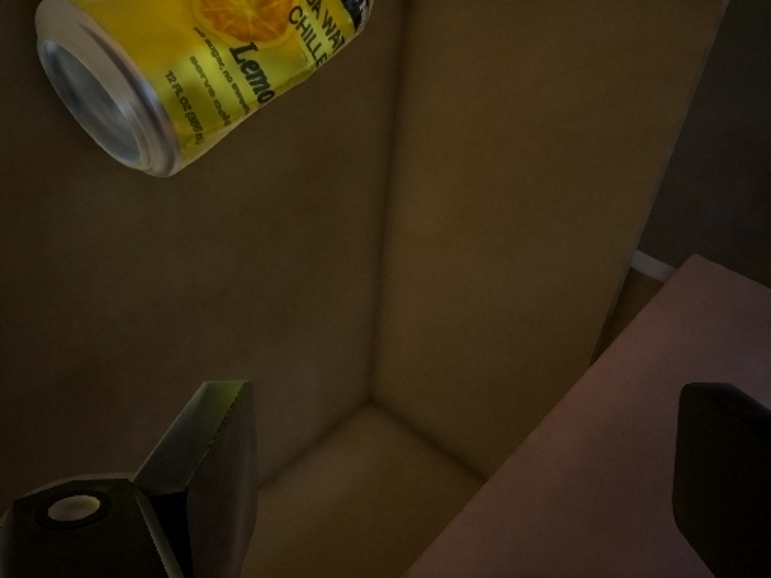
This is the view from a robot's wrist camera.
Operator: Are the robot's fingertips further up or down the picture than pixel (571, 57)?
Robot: down
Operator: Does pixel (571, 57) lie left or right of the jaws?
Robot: right
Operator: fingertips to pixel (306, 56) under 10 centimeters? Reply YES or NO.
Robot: NO
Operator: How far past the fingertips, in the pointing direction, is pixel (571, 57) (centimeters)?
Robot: 26 centimeters
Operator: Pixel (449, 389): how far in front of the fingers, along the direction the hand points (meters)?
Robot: 0.40 meters
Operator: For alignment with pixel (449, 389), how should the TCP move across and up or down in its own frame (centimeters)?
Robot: 3 centimeters to the right, 12 centimeters down
